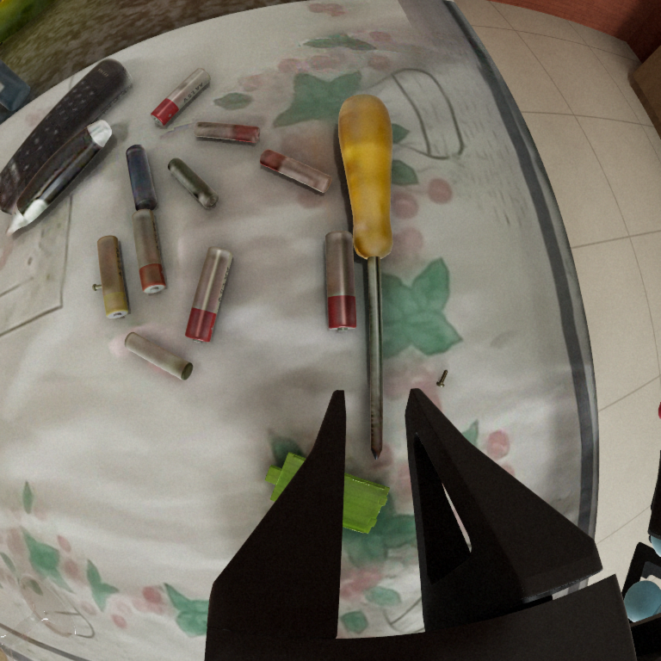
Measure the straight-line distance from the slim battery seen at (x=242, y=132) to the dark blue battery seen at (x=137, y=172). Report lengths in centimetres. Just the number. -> 6.9
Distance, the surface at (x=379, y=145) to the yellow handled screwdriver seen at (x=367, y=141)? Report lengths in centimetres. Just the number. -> 0.7
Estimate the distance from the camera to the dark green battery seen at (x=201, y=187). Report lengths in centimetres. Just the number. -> 17.2
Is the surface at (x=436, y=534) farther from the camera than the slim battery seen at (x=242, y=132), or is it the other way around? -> slim battery seen at (x=242, y=132)
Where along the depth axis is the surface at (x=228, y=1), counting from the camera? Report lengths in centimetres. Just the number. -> 20.0
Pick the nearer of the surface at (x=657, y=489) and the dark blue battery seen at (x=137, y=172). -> surface at (x=657, y=489)
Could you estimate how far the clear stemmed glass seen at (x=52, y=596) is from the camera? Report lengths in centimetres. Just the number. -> 15.7
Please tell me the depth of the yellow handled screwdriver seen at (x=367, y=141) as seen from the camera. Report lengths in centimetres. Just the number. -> 15.4
